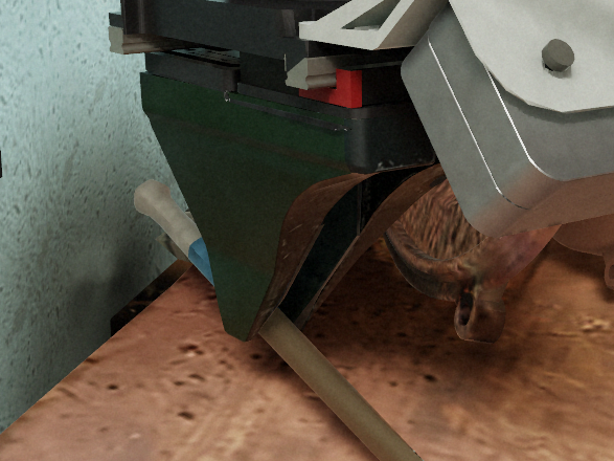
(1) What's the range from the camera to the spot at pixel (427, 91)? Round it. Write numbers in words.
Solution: Twenty-three centimetres
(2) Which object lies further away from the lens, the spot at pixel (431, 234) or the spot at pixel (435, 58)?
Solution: The spot at pixel (431, 234)
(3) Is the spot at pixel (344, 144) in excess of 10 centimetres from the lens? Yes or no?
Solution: Yes
